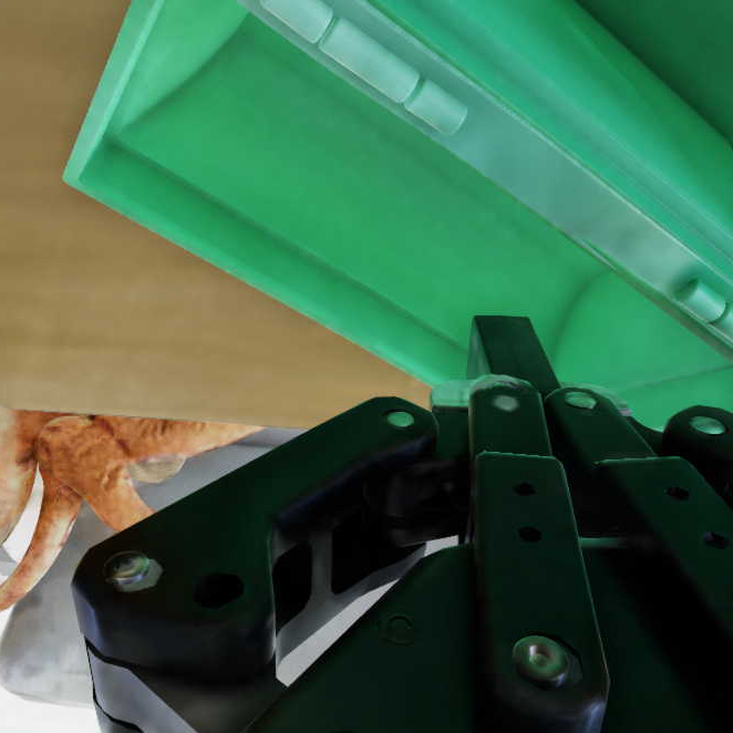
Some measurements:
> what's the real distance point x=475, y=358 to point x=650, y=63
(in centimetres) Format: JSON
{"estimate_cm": 7.1}
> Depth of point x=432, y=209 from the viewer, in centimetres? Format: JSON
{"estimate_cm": 18.6}
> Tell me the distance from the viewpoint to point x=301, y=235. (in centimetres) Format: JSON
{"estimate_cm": 17.6}
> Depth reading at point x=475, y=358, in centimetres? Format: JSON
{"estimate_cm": 15.8}
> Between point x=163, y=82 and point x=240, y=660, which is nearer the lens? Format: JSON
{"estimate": "point x=240, y=660"}
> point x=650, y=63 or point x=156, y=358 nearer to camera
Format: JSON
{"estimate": "point x=650, y=63"}
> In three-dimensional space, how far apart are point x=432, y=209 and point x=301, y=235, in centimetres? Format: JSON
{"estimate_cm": 3.4}
